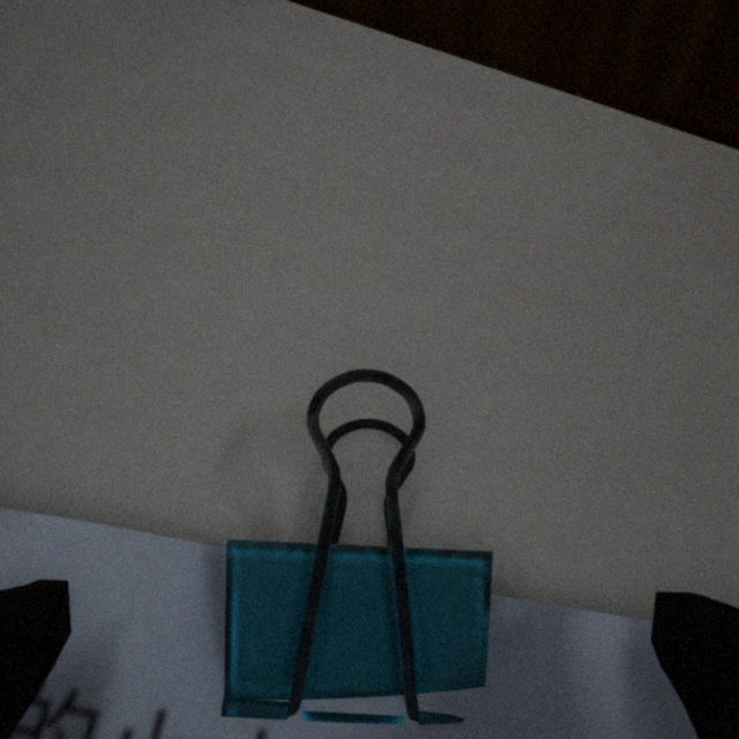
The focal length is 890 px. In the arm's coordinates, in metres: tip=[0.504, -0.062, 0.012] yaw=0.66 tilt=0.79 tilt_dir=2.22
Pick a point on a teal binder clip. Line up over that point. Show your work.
Teal binder clip: at (432, 640)
Going straight down, the gripper lands at: (363, 686)
Gap right in the image ≈ 0.011 m
Gap up in the image ≈ 0.007 m
Image right, in the arm's axes = (cos(yaw), sin(yaw)) = (cos(0.66), sin(0.66)) = (0.790, 0.613)
Image up, in the arm's axes = (-sin(yaw), cos(yaw)) = (-0.613, 0.790)
Move = gap right * image right + gap up * image up = 0.011 * (0.790, 0.613) + 0.007 * (-0.613, 0.790) = (0.004, 0.012) m
Goal = tip + move = (0.504, -0.062) + (0.004, 0.012) = (0.508, -0.050) m
Distance to move = sqrt(0.004^2 + 0.012^2) = 0.013 m
Lined up before moving (within 0.02 m)? 0.013 < 0.02, so yes
